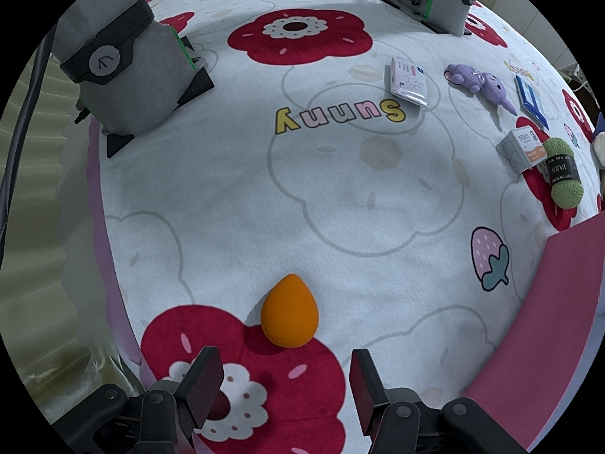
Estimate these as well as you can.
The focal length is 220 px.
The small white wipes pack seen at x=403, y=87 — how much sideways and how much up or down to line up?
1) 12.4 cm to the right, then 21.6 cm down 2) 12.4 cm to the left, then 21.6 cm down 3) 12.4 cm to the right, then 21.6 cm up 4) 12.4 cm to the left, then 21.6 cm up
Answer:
3
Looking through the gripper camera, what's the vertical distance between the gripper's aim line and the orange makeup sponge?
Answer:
0.4 cm up
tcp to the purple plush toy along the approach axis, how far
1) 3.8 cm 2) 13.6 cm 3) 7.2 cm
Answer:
2
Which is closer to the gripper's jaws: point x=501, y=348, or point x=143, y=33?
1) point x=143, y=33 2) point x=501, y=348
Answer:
2
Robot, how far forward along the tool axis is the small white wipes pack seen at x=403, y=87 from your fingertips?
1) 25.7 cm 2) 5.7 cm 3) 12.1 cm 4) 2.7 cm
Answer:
3
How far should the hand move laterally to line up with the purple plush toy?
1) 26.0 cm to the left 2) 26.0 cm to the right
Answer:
2
